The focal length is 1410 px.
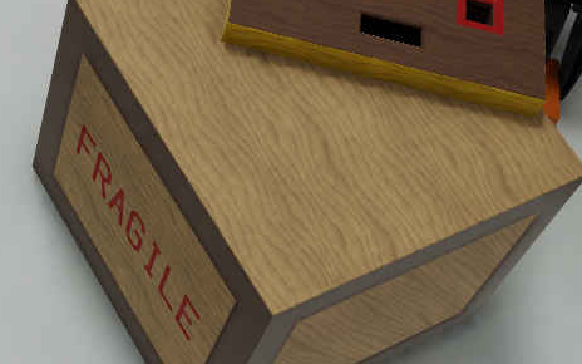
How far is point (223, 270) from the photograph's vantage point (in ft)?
2.178

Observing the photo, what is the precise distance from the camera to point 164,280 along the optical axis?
2.385 ft

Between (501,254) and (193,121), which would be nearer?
(193,121)

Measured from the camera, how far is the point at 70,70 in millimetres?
739

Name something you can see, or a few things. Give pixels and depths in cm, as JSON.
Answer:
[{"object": "crate", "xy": [280, 180], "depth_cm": 67.7}]

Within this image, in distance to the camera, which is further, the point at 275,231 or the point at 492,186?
the point at 492,186

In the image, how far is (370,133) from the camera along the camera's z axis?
708mm

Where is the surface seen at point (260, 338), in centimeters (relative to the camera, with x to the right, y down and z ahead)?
(-1.4, 7.3, 65.6)

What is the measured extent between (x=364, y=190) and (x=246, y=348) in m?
0.096

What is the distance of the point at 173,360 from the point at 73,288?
0.087 meters

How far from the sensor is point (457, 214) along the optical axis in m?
0.695

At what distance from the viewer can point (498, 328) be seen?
86.7 centimetres

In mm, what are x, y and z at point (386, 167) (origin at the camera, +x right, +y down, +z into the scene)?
(47, -7, 699)

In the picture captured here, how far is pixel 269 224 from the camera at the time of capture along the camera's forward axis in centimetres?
66.2

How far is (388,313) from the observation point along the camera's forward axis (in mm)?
745

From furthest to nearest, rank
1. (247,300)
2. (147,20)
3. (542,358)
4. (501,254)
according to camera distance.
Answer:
(542,358), (501,254), (147,20), (247,300)

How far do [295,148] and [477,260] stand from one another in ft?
0.429

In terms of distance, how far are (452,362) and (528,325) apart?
61 mm
